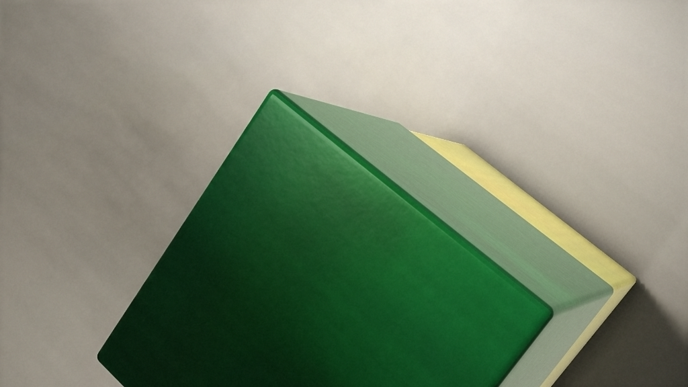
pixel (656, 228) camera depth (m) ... 0.215
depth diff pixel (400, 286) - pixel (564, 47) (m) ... -0.093
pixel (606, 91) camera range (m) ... 0.220
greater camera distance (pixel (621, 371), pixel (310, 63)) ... pixel (310, 63)
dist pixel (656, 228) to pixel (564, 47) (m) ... 0.045
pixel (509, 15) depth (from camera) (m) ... 0.229
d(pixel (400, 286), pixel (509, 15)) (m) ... 0.116
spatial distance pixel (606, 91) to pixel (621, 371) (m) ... 0.062
